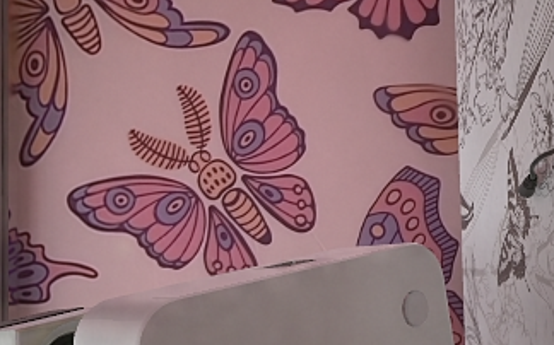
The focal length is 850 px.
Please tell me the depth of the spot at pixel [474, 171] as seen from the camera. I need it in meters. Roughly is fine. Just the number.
0.61
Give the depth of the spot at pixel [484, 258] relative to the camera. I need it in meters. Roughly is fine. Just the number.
0.58
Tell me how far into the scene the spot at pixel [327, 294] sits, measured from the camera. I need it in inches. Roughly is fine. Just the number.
6
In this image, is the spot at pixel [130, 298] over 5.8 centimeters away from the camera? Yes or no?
yes
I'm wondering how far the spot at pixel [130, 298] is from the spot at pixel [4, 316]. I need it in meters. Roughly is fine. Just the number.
0.61
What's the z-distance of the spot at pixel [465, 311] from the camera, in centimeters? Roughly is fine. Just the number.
63
